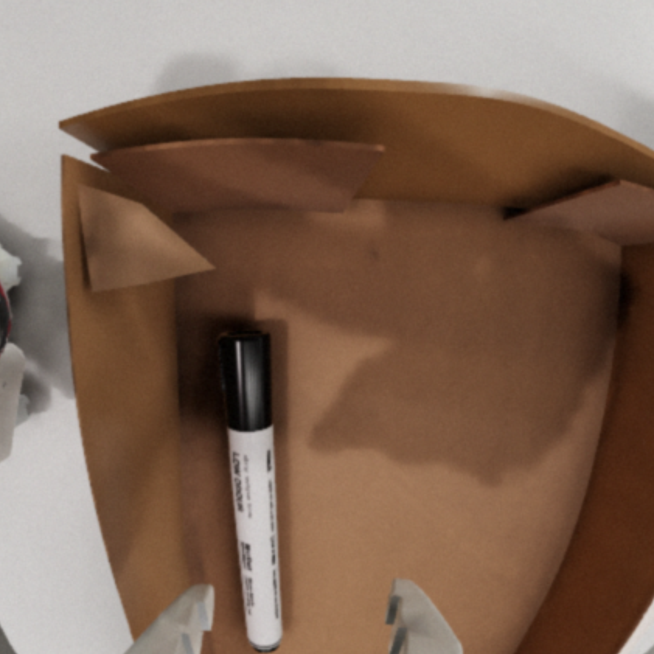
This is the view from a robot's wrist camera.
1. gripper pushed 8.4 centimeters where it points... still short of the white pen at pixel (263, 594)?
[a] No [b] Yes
a
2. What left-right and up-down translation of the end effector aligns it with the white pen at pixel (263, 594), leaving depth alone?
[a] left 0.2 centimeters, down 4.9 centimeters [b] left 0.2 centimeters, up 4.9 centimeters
a
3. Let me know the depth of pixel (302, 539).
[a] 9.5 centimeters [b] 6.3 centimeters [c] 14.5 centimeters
c
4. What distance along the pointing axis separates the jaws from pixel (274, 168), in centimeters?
1.9 centimeters
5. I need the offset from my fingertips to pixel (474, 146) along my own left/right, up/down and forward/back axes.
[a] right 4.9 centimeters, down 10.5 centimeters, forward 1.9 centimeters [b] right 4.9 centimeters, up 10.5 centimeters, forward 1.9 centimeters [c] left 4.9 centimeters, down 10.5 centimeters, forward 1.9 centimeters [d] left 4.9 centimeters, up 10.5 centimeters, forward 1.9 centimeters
b
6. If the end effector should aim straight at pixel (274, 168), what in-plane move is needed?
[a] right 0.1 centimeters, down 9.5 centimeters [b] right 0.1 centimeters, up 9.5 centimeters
b
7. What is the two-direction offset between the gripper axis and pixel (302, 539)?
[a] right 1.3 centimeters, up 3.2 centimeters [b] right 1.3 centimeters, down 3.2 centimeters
b
